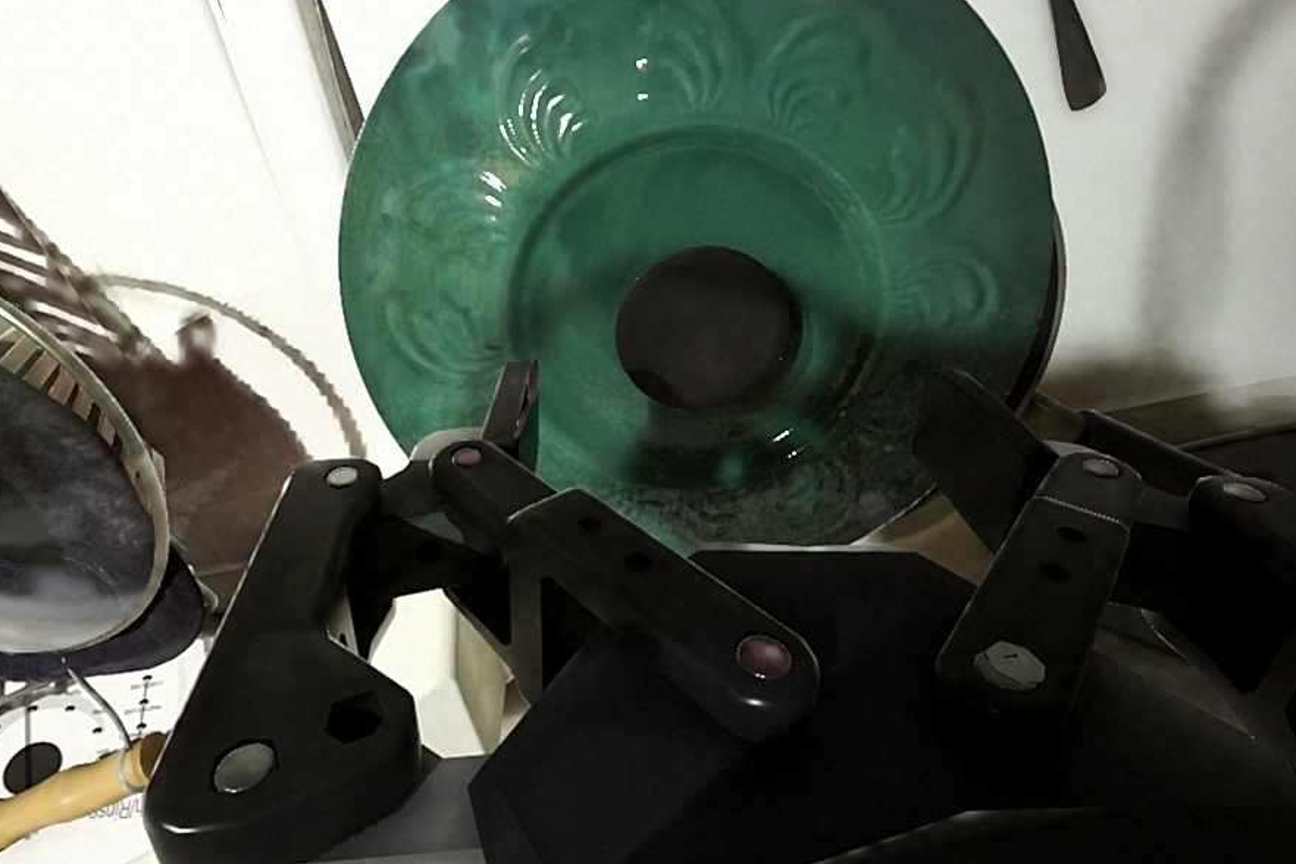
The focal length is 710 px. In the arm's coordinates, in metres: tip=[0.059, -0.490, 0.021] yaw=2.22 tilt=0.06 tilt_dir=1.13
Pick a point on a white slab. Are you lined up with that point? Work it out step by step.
White slab: pixel (163, 215)
Going straight down, the gripper lands at: (693, 302)
Offset right in the image ≈ -0.223 m
Offset up in the image ≈ -0.014 m, ignoring height (the point only appears above the landing spot because of the viewpoint)
Image right, in the arm's axes = (cos(yaw), sin(yaw)) = (cos(2.22), sin(2.22)) = (-0.605, 0.797)
Image up, in the arm's axes = (-sin(yaw), cos(yaw)) = (-0.797, -0.605)
Move = offset right × image right + offset up × image up = -0.223 × (-0.605, 0.797) + (-0.014) × (-0.797, -0.605) = (0.146, -0.169) m
Goal = tip + move = (0.059, -0.490) + (0.146, -0.169) = (0.205, -0.659) m
Length of the move = √(0.146² + (-0.169)²) = 0.223 m
Lined up (within 0.02 m)? 0.223 ≥ 0.02, so no
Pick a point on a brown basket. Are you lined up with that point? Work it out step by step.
Brown basket: pixel (53, 805)
Going straight down, the gripper lands at: (693, 302)
Offset right in the image ≈ -0.281 m
Offset up in the image ≈ -0.266 m
Image right, in the arm's axes = (cos(yaw), sin(yaw)) = (cos(2.22), sin(2.22)) = (-0.605, 0.797)
Image up, in the arm's axes = (-sin(yaw), cos(yaw)) = (-0.797, -0.605)
Move = offset right × image right + offset up × image up = -0.281 × (-0.605, 0.797) + (-0.266) × (-0.797, -0.605) = (0.382, -0.063) m
Goal = tip + move = (0.059, -0.490) + (0.382, -0.063) = (0.441, -0.553) m
Length of the move = √(0.382² + (-0.063)²) = 0.387 m
Lined up (within 0.02 m)? 0.387 ≥ 0.02, so no
